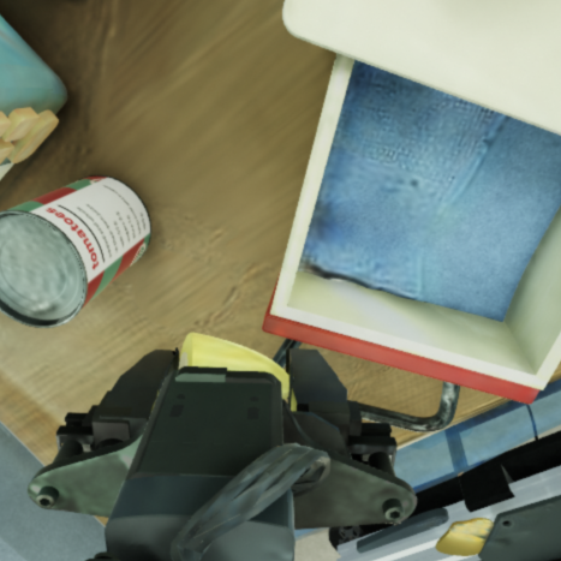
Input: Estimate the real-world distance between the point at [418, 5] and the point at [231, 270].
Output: Around 18 cm, point to point.
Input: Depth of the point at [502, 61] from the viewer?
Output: It's about 15 cm away.
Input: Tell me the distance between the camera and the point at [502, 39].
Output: I'd say 15 cm.
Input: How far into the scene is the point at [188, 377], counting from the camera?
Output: 11 cm or so.
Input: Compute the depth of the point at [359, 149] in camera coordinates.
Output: The depth is 22 cm.
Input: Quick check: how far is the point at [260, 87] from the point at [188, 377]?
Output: About 18 cm.
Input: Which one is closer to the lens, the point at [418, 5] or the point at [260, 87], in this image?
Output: The point at [418, 5] is closest.
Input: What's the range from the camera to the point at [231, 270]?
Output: Around 29 cm.
